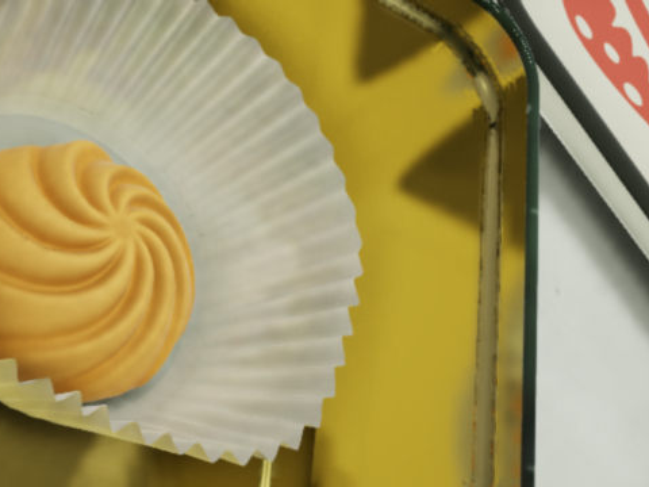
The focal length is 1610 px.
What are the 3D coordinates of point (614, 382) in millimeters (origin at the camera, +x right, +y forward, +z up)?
(60, 335, -29)

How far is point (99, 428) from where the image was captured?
0.217 metres

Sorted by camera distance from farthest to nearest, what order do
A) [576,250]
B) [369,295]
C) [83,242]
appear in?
[576,250] > [369,295] > [83,242]

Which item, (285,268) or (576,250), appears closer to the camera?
(285,268)

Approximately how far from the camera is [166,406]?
0.253 meters

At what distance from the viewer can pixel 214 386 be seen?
0.254 meters

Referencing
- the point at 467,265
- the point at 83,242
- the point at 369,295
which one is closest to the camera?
the point at 83,242

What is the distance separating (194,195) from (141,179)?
0.066 ft

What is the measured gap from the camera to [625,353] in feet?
1.120

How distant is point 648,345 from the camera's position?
0.347m

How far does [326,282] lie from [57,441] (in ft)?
0.162

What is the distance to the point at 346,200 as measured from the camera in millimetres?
261

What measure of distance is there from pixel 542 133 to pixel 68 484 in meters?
0.153

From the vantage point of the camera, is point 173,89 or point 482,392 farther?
point 173,89

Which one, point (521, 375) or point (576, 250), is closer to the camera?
point (521, 375)

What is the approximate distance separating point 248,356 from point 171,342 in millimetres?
13

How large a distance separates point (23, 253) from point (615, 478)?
144 mm

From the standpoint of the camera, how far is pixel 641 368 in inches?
13.49

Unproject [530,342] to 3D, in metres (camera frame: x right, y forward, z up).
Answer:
(0.030, 0.236, -0.015)

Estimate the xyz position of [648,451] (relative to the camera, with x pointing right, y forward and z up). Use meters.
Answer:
(0.067, 0.333, -0.043)

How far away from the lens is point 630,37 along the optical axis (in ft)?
1.253

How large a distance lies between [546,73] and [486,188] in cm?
7.4

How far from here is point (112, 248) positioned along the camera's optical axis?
0.236 meters
